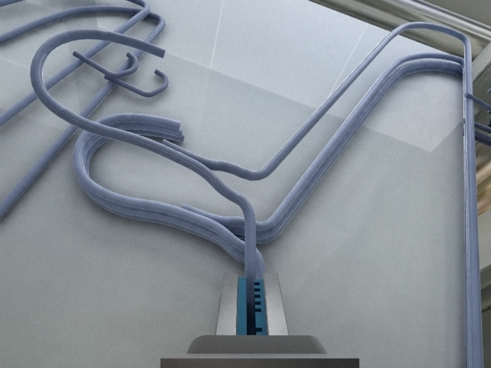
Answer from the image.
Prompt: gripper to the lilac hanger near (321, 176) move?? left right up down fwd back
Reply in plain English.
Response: I'd say 4.6 cm to the right, 1.4 cm up and 11.1 cm forward.

